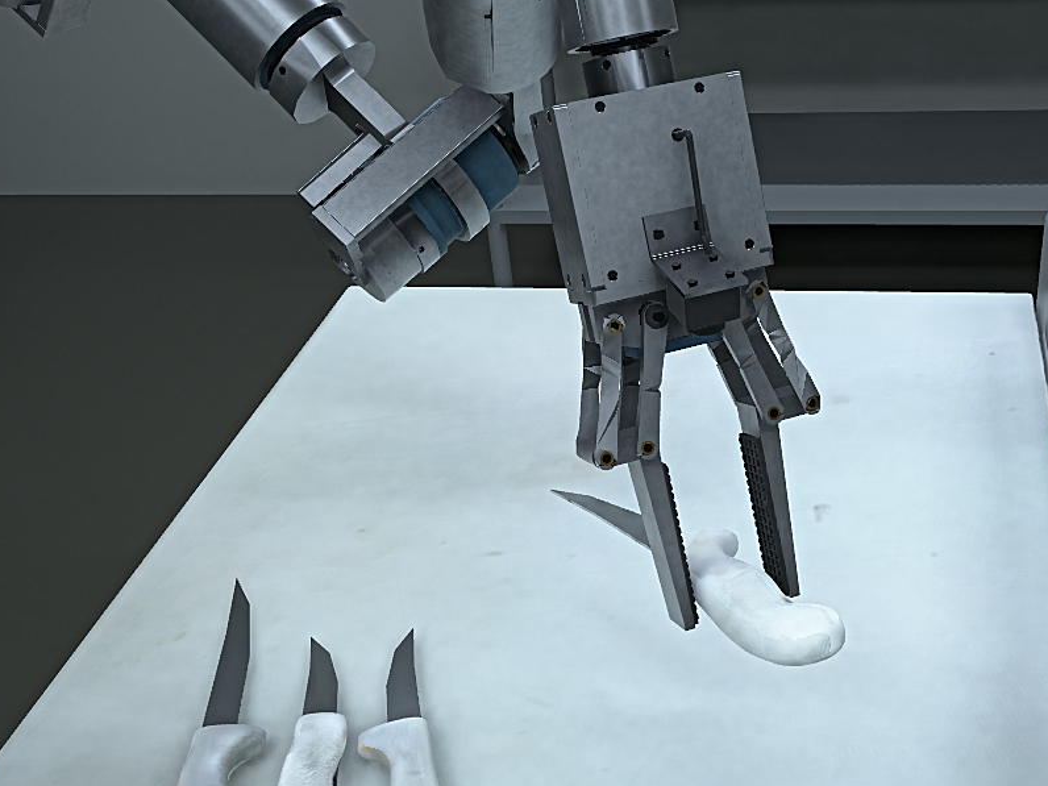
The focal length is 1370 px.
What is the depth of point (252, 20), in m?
0.784
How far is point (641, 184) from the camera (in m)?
0.552
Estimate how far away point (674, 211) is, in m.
0.556
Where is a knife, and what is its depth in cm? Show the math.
Position in the image: (312, 739)
Endpoints: (281, 768), (338, 772)
Size in the image = sqrt((338 - 281)^2 + (772 - 768)^2) = 57 px
Real size ≈ 3.1 cm
Depth = focal length * real size / size in the image = 1370 * 3.1 / 57 = 74.5 cm
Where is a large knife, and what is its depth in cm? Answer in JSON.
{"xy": [722, 578], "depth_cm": 58.0}
